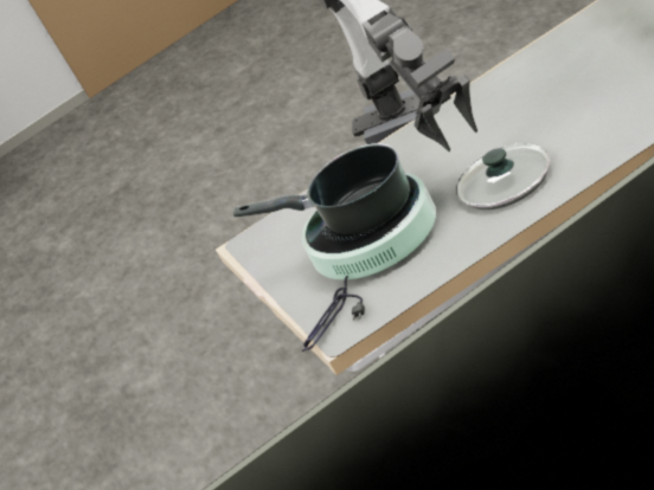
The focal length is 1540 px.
So how much further back is point column 566, row 25 than point column 533, row 482, then?

5 feet

What's the depth to the black power cord at column 357, row 308?

10 feet

Can you tell how far point column 600, row 150 is from the camera?

10 feet

Tell me the distance between the black pot at column 361, row 201 and the clear glass pot lid at column 495, row 169.

1 foot

In this picture, how far from the camera is point column 338, row 269?

10 feet

Compute the depth of the clear glass pot lid at column 495, row 169 in camera coordinates.

10 feet

